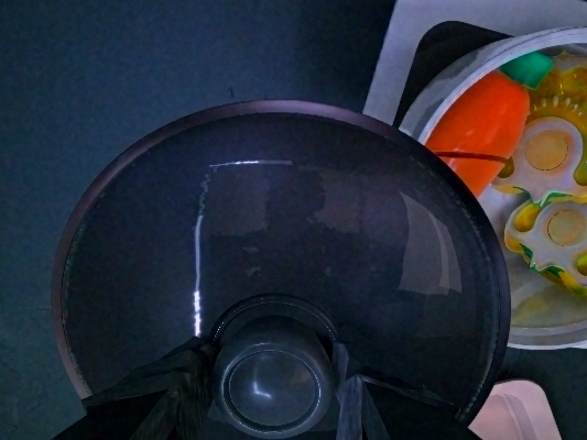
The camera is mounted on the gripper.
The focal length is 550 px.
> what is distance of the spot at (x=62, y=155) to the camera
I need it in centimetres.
~27.8 cm
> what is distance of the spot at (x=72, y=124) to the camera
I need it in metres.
~0.273 m
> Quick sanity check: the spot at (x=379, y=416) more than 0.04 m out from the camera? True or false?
true
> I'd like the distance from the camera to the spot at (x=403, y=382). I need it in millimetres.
~99 mm
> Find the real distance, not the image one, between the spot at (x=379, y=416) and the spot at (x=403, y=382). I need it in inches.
~0.5 in
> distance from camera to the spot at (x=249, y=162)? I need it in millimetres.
~120 mm
